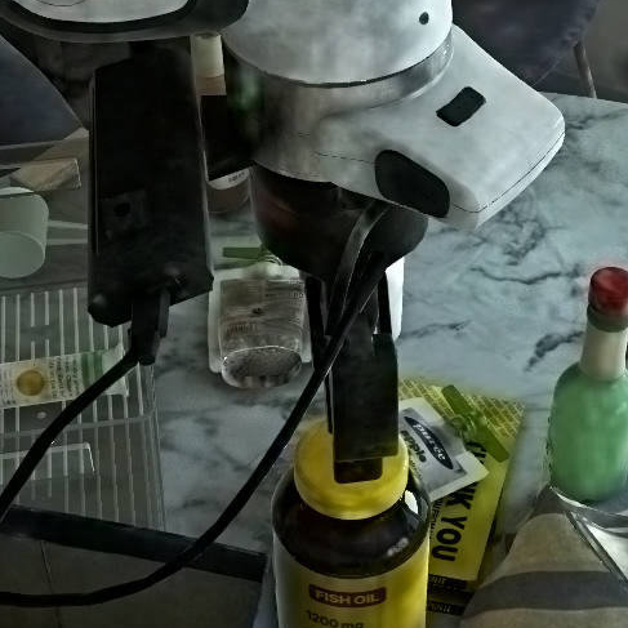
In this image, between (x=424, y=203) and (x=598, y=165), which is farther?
(x=598, y=165)

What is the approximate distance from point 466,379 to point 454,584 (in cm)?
16.7

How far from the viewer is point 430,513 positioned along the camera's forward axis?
74.5 cm

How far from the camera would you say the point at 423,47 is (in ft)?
1.72

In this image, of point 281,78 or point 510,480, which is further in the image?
point 510,480

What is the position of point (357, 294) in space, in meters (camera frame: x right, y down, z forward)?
(0.016, -0.007, 0.534)

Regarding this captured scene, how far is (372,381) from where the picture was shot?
0.59 m

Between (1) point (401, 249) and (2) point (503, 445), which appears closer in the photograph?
(1) point (401, 249)

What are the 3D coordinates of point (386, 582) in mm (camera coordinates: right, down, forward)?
(36, 130, 733)

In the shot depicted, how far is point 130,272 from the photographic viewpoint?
523 mm

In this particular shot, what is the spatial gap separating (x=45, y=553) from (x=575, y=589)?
27.5cm

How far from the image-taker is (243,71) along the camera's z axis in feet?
1.75

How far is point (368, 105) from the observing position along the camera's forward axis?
1.728 ft

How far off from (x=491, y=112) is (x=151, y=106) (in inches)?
5.43

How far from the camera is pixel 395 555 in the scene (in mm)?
724

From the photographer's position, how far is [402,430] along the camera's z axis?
2.999 feet

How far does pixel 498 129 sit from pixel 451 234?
54.8cm
